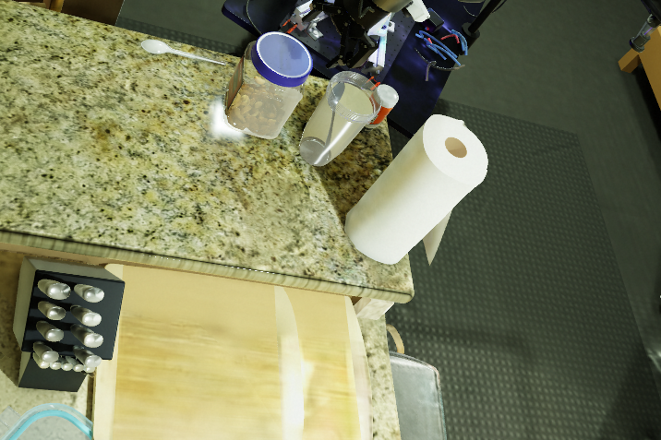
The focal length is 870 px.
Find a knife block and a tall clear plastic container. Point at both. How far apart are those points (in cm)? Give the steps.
Knife block: at (76, 330), depth ≈ 116.4 cm
Tall clear plastic container: at (326, 129), depth ≈ 158.9 cm
Difference across the image ≈ 45.4 cm
Depth difference = 158.9 - 116.4 = 42.5 cm
Total distance = √(difference across the image² + depth difference²) = √(45.4² + 42.5²) = 62.2 cm
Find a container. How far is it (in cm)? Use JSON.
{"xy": [259, 118], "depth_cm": 161.4}
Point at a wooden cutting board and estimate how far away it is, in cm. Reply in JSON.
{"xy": [166, 398], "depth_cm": 139.1}
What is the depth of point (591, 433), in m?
2.878
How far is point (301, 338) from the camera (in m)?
1.559
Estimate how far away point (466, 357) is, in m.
2.839
